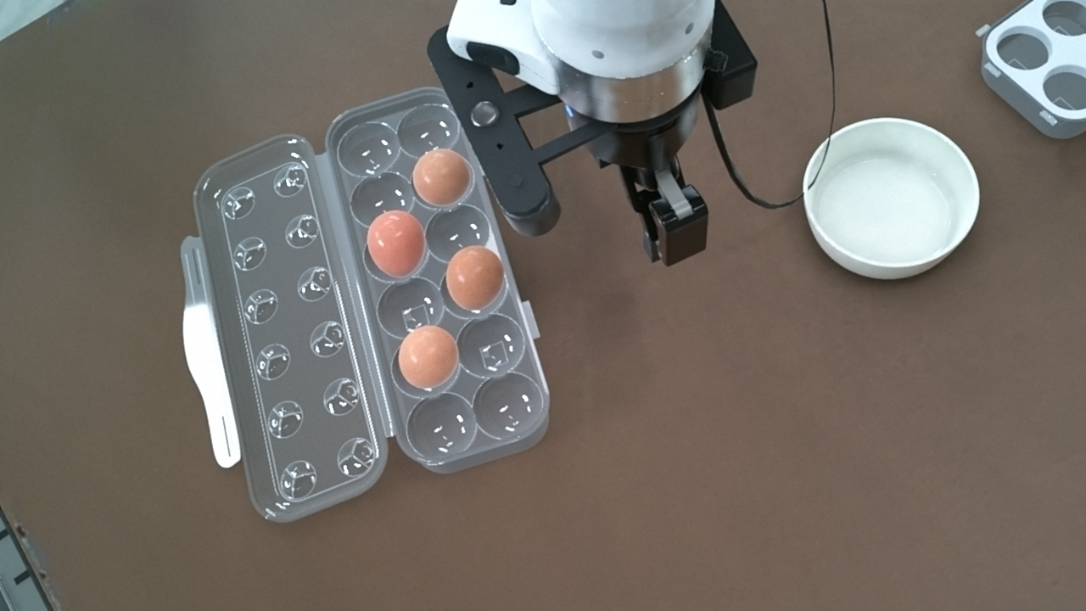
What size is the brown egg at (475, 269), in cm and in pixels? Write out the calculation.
True size ≈ 4.6 cm
Edge pixels: (475, 246), (475, 310)
Apparent size = 310 - 246 = 64 px
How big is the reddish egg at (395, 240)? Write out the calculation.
True size ≈ 4.5 cm
Edge pixels: (375, 220), (418, 264)
Apparent size = √((418 - 375)² + (264 - 220)²) = 62 px
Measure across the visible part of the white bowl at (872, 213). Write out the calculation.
True size ≈ 12.2 cm
Edge pixels: (828, 255), (947, 137)
Apparent size = √((947 - 828)² + (255 - 137)²) = 168 px
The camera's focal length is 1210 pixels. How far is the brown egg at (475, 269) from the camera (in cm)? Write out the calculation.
Distance = focal length × true size / apparent size = 1210 × 4.6 / 64 = 87.0 cm
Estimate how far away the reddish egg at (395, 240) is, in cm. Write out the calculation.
Distance = focal length × true size / apparent size = 1210 × 4.5 / 62 = 87.8 cm
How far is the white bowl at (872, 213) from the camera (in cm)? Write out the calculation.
Distance = focal length × true size / apparent size = 1210 × 12.2 / 168 = 87.9 cm
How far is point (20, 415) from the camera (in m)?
0.90
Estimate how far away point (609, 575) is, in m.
0.80
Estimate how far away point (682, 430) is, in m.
0.83
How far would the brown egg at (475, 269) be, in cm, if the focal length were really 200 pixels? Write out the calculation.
Distance = focal length × true size / apparent size = 200 × 4.6 / 64 = 14.4 cm
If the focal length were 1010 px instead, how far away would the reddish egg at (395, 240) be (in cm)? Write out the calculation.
Distance = focal length × true size / apparent size = 1010 × 4.5 / 62 = 73.3 cm
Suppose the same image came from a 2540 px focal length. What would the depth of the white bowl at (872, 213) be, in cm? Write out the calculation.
Distance = focal length × true size / apparent size = 2540 × 12.2 / 168 = 184.5 cm
